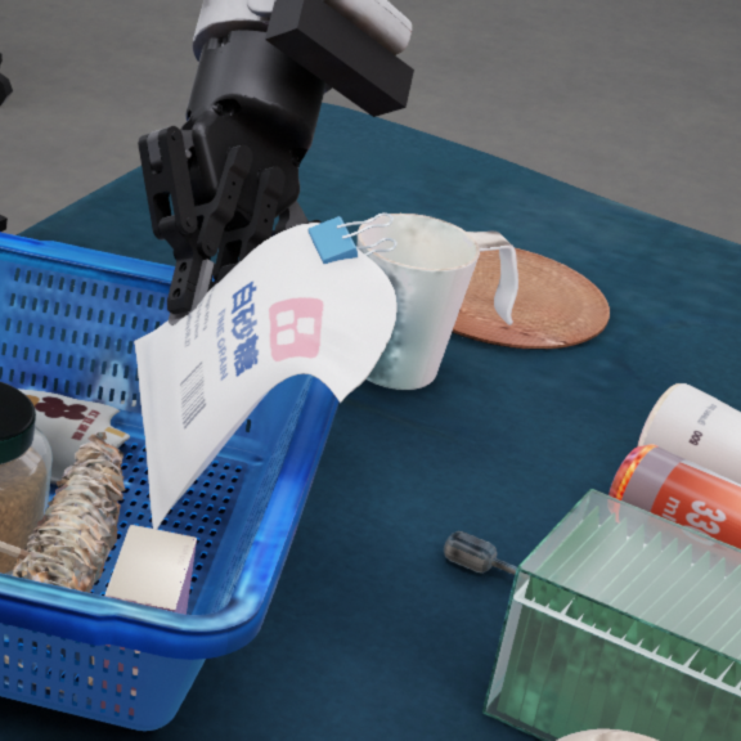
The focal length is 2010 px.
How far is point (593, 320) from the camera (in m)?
1.466
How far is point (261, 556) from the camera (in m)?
0.998
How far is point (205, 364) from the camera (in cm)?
105.6
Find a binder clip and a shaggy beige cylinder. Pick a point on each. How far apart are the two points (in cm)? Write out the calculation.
Binder clip: at (336, 234), depth ~ 106.4 cm
Shaggy beige cylinder: at (86, 530), depth ~ 110.2 cm
Difference across the image ~ 20.8 cm
Depth difference = 110.2 - 106.4 = 3.8 cm
Distance = sqrt(difference across the image**2 + depth difference**2) = sqrt(20.8**2 + 3.8**2) = 21.1 cm
